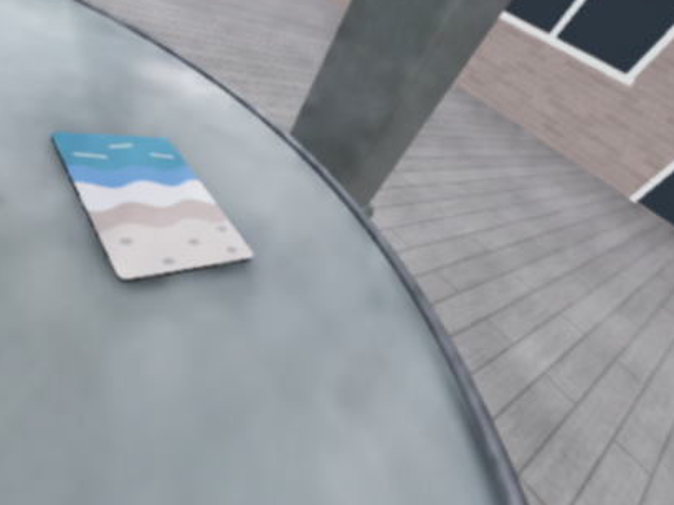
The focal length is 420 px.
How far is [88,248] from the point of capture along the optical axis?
16.7cm

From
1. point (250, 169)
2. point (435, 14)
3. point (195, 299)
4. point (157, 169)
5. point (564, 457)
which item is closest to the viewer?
point (195, 299)

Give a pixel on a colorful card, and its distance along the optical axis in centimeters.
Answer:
[126,212], 19.2 centimeters

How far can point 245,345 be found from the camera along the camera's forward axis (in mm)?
175

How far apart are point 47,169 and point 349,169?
0.314m

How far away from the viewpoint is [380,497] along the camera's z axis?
0.514 ft

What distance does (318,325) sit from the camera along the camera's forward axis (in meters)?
0.209

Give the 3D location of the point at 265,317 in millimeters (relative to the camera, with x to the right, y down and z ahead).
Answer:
(-37, 32, 194)

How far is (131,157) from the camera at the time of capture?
0.227 m

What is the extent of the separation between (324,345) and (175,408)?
0.082 metres

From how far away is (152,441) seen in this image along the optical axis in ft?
0.404

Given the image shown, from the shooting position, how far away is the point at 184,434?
131mm

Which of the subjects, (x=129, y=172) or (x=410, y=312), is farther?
(x=410, y=312)

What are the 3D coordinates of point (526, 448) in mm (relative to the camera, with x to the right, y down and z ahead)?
(535, 608, 1397)

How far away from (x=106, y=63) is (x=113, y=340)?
0.860 feet

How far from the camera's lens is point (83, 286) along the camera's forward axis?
15.1 centimetres

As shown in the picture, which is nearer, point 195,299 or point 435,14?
point 195,299

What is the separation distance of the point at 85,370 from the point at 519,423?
5.168 feet
